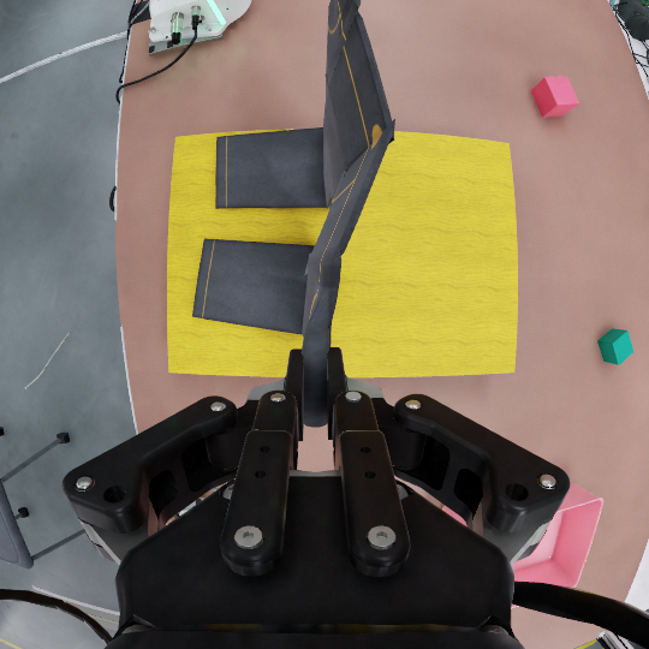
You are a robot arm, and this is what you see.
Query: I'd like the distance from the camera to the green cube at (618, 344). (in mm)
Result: approximately 569 millimeters
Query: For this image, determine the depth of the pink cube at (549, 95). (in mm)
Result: approximately 529 millimeters
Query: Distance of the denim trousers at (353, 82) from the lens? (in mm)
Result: approximately 195 millimeters
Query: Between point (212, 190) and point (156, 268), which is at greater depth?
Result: point (156, 268)
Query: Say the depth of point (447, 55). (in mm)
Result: approximately 573 millimeters
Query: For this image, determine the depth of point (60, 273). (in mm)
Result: approximately 1352 millimeters
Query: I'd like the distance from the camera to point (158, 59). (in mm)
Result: approximately 569 millimeters
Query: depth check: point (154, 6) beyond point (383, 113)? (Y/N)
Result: Y
